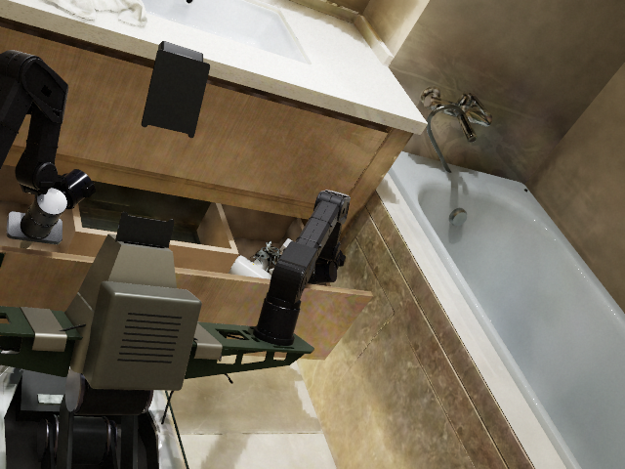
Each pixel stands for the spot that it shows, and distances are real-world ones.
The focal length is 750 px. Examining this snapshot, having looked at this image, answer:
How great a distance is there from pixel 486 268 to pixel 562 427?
0.594m

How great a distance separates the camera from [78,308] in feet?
4.518

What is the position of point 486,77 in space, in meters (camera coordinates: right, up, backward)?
(0.547, 0.492, -2.341)

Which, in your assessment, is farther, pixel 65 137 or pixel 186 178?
pixel 186 178

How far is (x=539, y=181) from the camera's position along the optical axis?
2.721m

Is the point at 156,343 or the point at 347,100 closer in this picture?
the point at 156,343

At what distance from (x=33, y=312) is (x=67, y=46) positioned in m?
0.569

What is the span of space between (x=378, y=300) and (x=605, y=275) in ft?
2.792

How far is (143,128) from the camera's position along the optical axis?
176.3 centimetres

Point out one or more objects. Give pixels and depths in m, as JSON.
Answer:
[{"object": "hose", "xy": [434, 141], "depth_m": 2.345}]

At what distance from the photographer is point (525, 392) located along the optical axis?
1746 mm

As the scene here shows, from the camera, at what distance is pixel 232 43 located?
5.824 feet

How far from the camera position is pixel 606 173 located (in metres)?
2.489

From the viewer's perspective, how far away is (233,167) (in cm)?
193.7

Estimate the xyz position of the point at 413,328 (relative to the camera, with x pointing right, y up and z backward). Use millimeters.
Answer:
(264, -246, -1950)

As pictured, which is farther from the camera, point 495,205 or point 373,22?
point 495,205

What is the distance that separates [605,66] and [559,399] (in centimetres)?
110.0

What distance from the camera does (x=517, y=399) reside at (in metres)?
1.731
